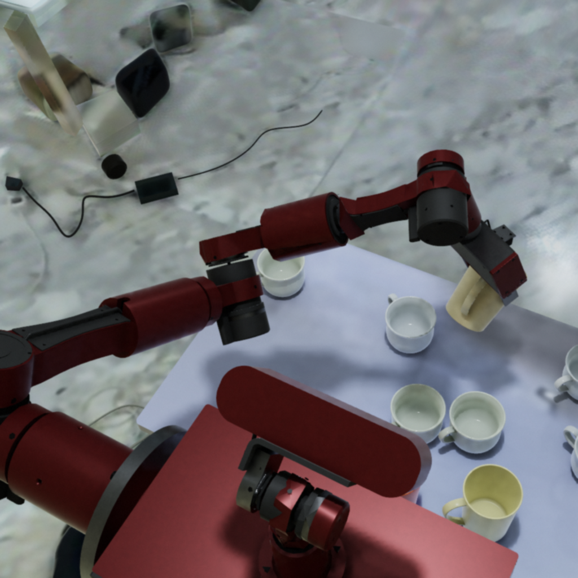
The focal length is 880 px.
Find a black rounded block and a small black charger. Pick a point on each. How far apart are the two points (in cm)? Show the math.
Black rounded block: pixel (148, 69), depth ≈ 299.2 cm
Small black charger: pixel (152, 188), depth ≈ 276.3 cm
Difference in the image plane ≈ 43.5 cm
Depth difference = 299.2 - 276.3 = 22.9 cm
Distance = √(difference in the image plane² + depth difference²) = √(43.5² + 22.9²) = 49.2 cm
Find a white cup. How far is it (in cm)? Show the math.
Location: (414, 325)
Opposite edges: (405, 352), (413, 296)
Size in the image = √((413 - 405)² + (352 - 296)²) = 57 px
True size ≈ 9.5 cm
Distance from the camera = focal length · true size / size in the image = 880 · 9.5 / 57 = 146.7 cm
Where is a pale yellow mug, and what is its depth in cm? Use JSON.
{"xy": [498, 504], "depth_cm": 131.4}
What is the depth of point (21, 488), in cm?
86.9
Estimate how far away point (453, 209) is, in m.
1.019
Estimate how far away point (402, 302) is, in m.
1.485
